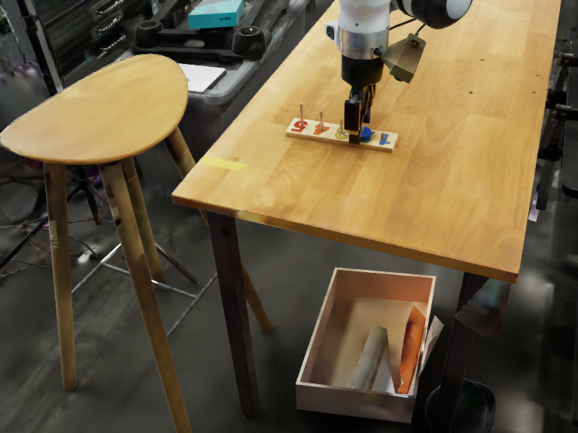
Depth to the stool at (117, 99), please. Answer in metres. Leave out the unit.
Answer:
1.30
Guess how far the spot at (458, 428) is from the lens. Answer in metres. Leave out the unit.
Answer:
1.43
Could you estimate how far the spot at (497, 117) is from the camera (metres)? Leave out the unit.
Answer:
1.23
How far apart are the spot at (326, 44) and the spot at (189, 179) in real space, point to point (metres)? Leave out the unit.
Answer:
0.60
